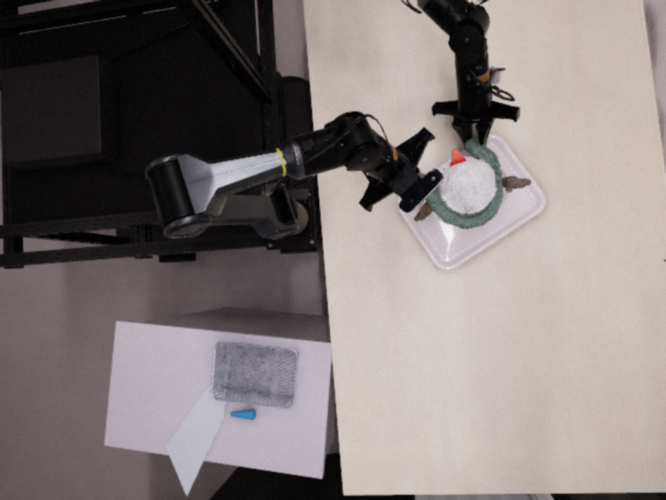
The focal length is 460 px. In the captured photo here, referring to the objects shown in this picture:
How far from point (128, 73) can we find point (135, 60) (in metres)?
0.035

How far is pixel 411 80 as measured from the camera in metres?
1.020

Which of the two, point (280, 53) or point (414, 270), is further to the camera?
point (280, 53)

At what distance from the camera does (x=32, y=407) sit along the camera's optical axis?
195.2 centimetres

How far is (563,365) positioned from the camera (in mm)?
939

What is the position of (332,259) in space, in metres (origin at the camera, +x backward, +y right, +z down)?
(-1.027, -0.001, 0.022)

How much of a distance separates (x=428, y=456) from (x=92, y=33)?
127.5cm

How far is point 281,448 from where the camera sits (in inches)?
41.89

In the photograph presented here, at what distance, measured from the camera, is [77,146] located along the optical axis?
1063 millimetres

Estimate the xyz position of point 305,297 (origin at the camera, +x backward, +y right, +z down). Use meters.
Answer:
(-1.787, -0.107, 0.183)

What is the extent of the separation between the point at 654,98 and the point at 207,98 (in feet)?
3.161

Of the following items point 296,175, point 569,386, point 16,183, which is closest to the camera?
point 296,175

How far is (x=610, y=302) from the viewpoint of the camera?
93.1 cm

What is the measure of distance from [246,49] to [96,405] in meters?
1.585

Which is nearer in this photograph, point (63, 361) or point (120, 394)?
point (120, 394)

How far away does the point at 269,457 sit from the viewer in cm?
106.8

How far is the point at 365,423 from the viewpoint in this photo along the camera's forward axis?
99.7 cm
